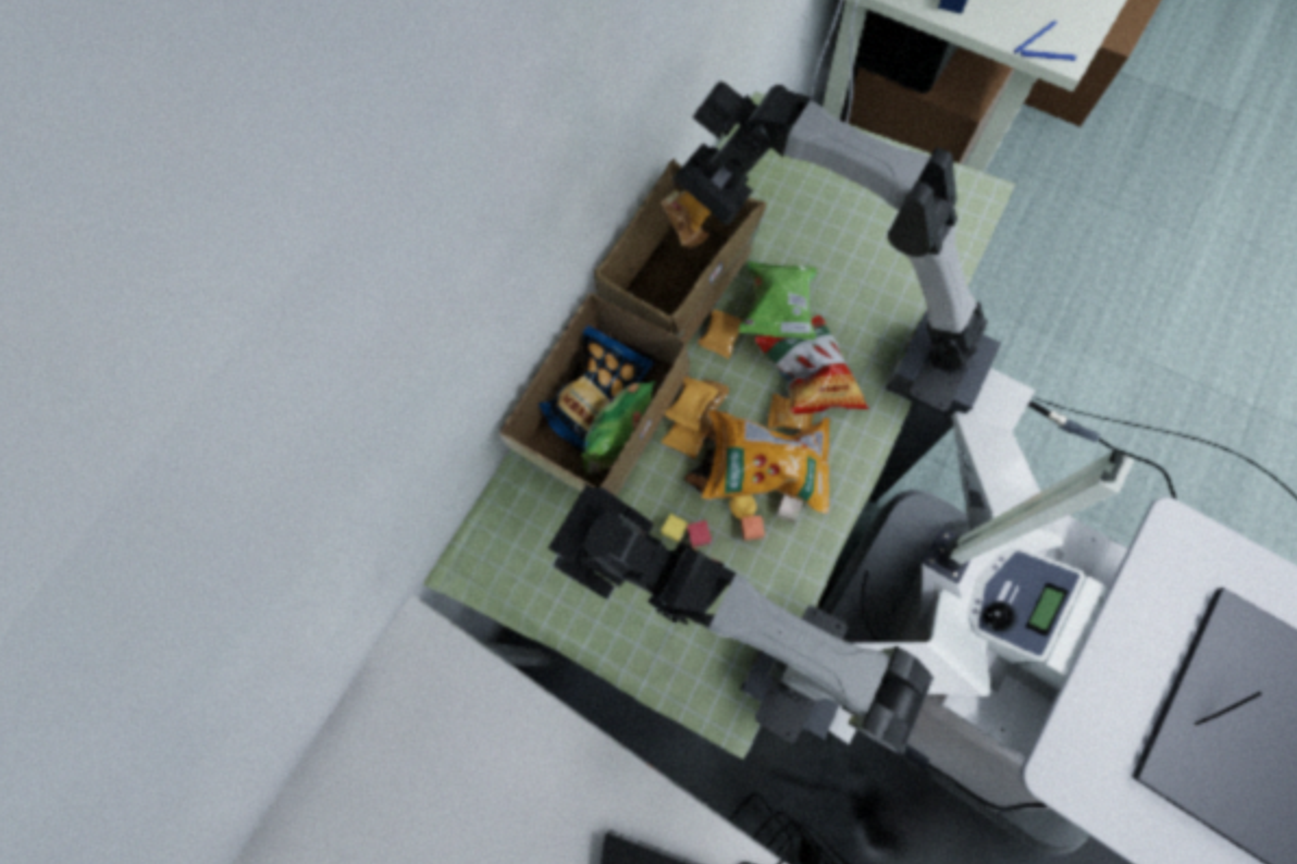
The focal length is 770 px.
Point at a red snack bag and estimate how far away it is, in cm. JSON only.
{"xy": [797, 362], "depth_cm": 141.0}
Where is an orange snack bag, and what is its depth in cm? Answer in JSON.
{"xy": [767, 453], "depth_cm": 130.4}
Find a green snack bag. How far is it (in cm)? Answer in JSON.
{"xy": [769, 316], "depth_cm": 142.2}
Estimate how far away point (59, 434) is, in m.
0.583
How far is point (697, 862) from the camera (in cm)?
116.4
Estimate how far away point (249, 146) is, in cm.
61.4
